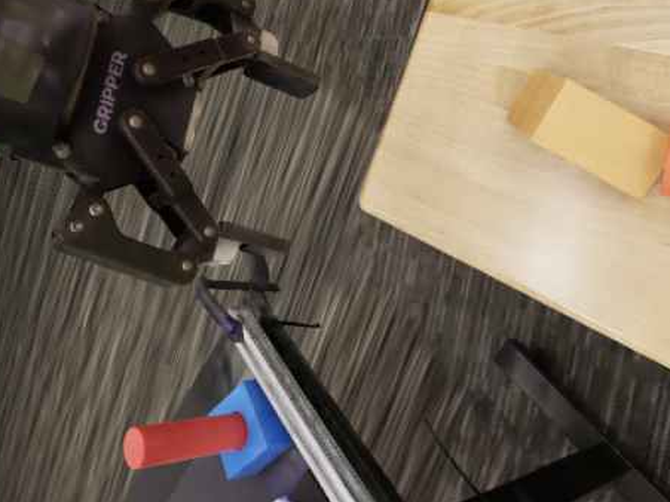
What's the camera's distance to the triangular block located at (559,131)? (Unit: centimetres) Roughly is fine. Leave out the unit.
32

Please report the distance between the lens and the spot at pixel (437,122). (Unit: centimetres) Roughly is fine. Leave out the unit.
43

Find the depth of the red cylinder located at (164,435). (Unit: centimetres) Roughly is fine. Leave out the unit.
59

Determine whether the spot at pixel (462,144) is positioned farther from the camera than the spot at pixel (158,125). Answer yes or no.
yes

